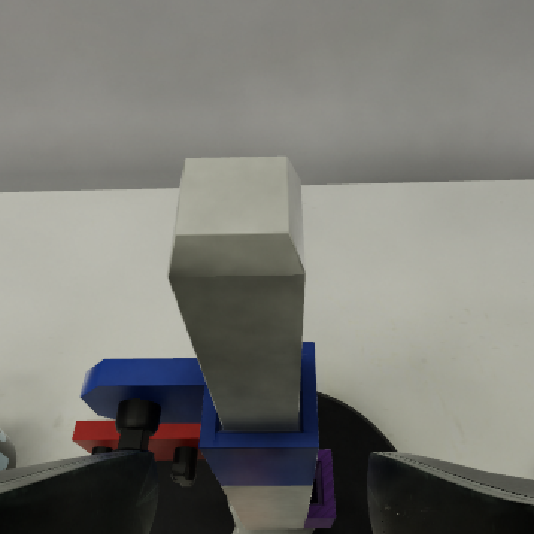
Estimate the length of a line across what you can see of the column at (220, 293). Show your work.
Actual size ≈ 1.8 cm
Edges: (173, 293), (303, 293)
Size in the image = 303 - 173 = 130 px
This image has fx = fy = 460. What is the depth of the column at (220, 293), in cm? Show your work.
Distance from the camera = focal length × actual size / size in the image = 460 × 1.8 / 130 = 6.4 cm
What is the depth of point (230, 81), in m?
0.435
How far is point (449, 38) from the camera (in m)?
0.408
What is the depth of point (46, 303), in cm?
42.6
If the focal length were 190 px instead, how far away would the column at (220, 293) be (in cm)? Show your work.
Distance from the camera = focal length × actual size / size in the image = 190 × 1.8 / 130 = 2.6 cm
